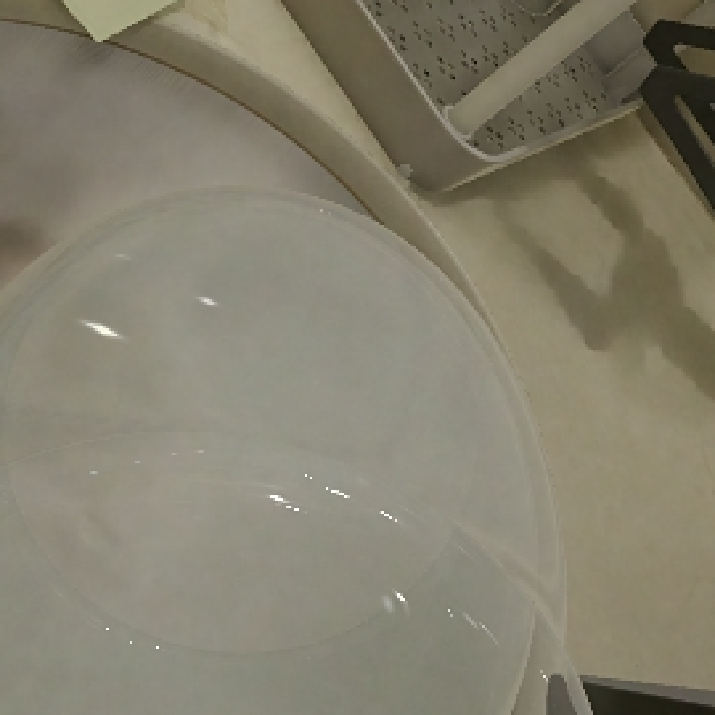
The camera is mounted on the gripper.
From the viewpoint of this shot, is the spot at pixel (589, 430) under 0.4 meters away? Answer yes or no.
no

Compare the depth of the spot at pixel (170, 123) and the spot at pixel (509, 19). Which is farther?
I'd go with the spot at pixel (509, 19).

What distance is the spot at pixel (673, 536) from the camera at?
0.623 meters or so.

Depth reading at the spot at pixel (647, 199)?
Close to 0.798 meters.

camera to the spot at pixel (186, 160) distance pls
Looks like 0.620 meters.

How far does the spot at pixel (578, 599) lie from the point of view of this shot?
Estimated at 0.548 meters.

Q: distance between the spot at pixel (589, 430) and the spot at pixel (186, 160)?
I get 0.229 meters.

